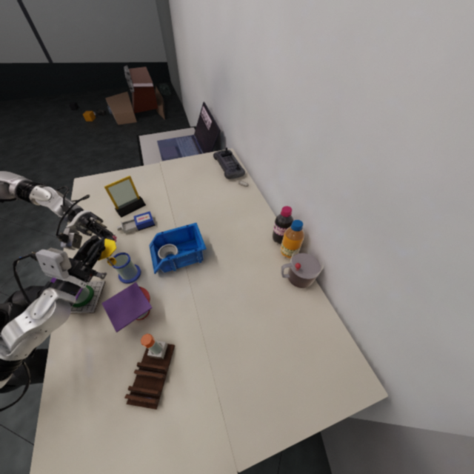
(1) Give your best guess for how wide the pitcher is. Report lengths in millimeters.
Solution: 96
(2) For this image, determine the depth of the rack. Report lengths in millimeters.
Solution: 561
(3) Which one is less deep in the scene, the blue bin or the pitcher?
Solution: pitcher
